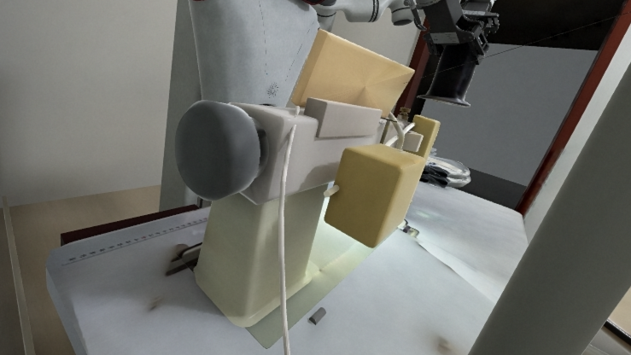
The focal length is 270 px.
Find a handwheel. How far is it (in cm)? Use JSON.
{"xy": [210, 130], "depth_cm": 19.8}
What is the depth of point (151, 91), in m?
1.934
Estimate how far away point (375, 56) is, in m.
0.294
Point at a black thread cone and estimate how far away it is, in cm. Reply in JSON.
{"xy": [456, 84], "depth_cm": 48.0}
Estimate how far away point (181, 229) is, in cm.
40.5
